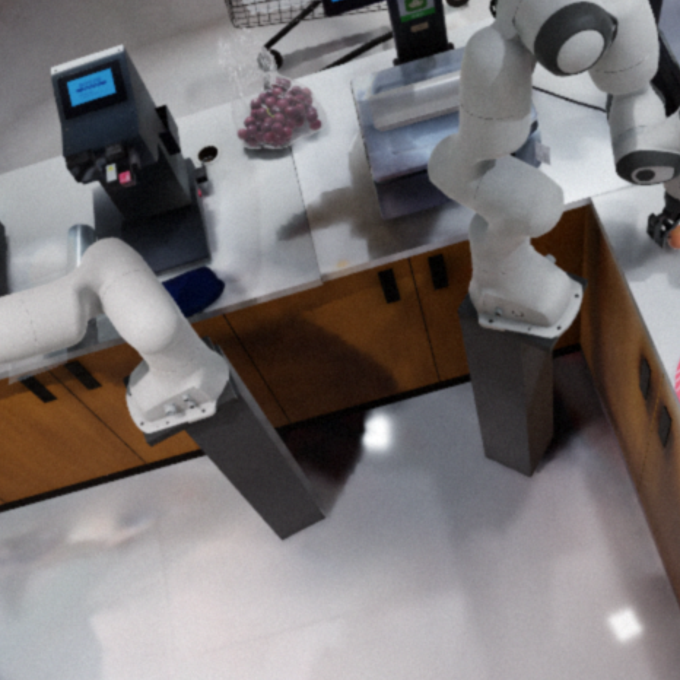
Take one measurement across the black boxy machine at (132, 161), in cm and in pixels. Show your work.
True span ~ 47.8 cm
Endpoints: (86, 55), (180, 269)
Span in pixels = sqrt((180 - 86)**2 + (269 - 55)**2) = 234 px
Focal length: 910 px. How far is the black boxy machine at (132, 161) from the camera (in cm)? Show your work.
Distance = focal length * true span / span in pixels = 910 * 47.8 / 234 = 185.9 cm
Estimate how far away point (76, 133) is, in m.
1.794
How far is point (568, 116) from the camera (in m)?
2.032
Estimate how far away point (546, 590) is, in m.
2.364
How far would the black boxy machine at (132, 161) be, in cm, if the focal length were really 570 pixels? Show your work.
Distance = focal length * true span / span in pixels = 570 * 47.8 / 234 = 116.4 cm
